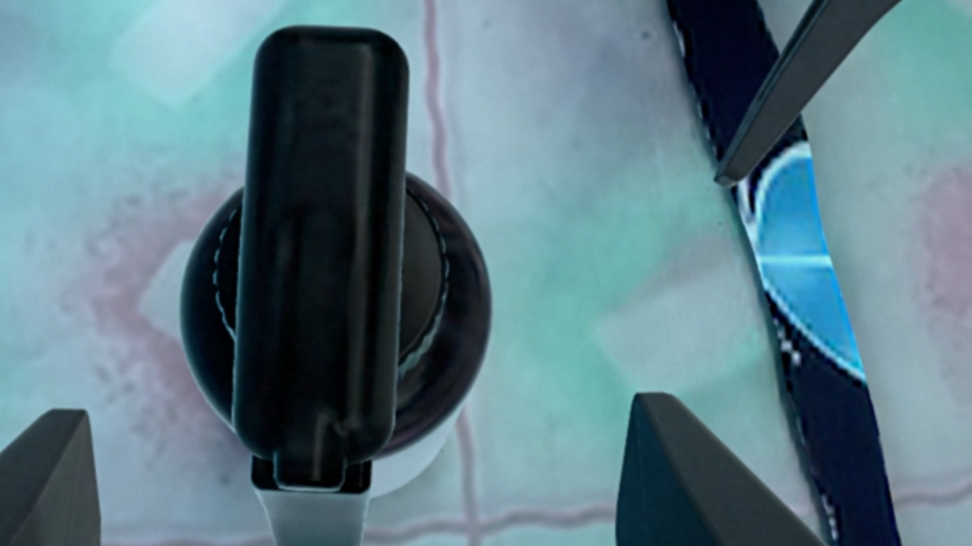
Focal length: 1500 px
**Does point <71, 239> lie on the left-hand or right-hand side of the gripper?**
Left.

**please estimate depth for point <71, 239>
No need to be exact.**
31 cm.

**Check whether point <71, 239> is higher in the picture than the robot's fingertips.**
Yes.

